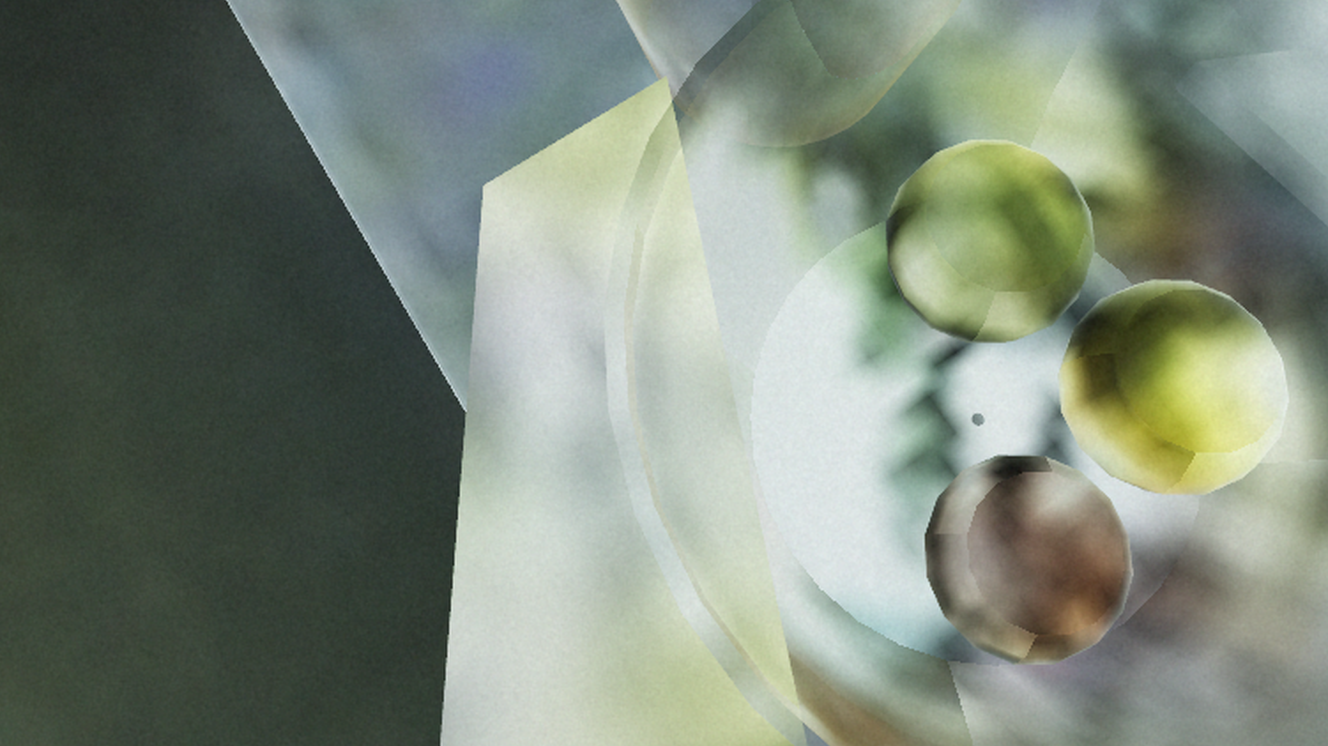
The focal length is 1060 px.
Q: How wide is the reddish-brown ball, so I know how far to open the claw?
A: 3.4 cm
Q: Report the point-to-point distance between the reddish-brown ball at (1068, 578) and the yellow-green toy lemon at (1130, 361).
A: 3.9 cm
